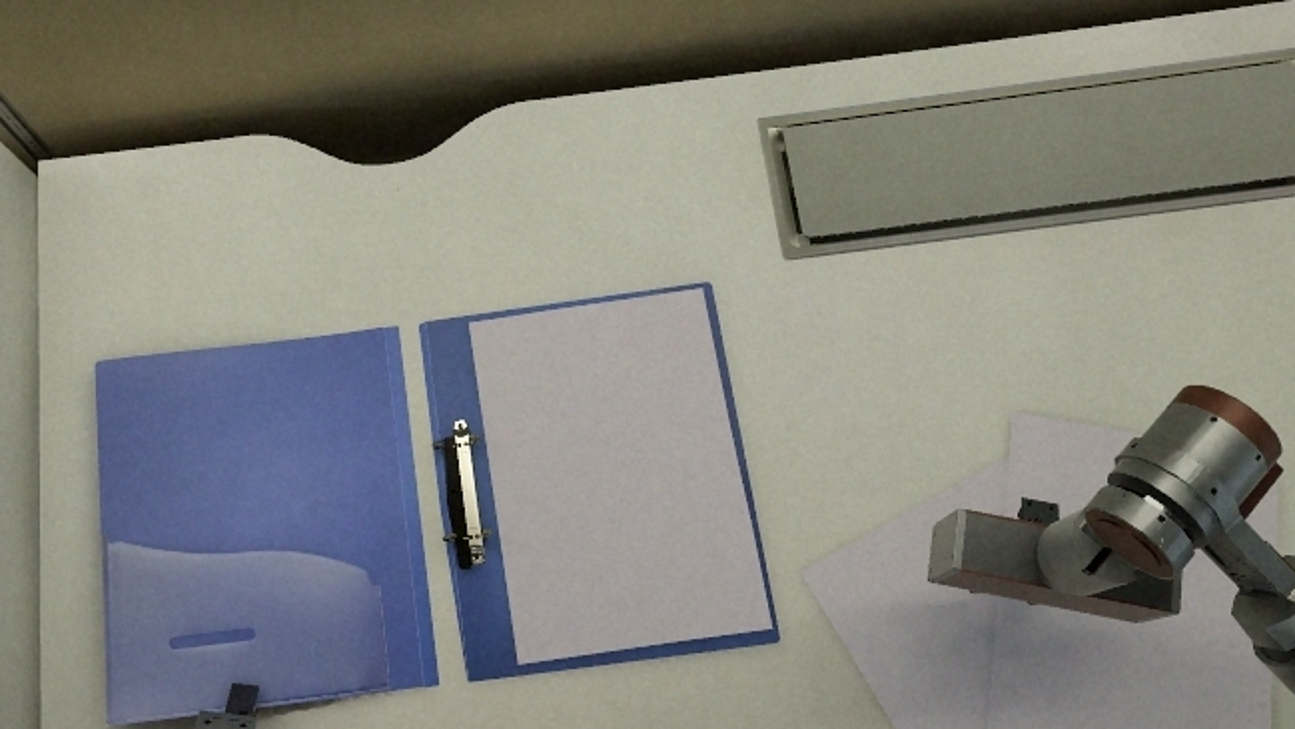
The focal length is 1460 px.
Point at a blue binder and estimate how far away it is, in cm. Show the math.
Position in the image: (260, 568)
Edges: (232, 345), (273, 706)
Span in the image = √((273 - 232)² + (706 - 345)²) = 363 px
True span ≈ 31.3 cm
Depth = focal length · true span / span in the image = 1460 · 31.3 / 363 = 125.9 cm
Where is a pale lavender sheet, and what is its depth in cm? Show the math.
Position in the image: (611, 456)
Edges: (595, 303), (645, 647)
Span in the image = √((645 - 595)² + (647 - 303)²) = 348 px
True span ≈ 29.6 cm
Depth = focal length · true span / span in the image = 1460 · 29.6 / 348 = 124.2 cm
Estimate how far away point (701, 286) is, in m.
1.301
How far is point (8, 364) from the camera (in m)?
1.278
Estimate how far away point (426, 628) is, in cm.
122.5
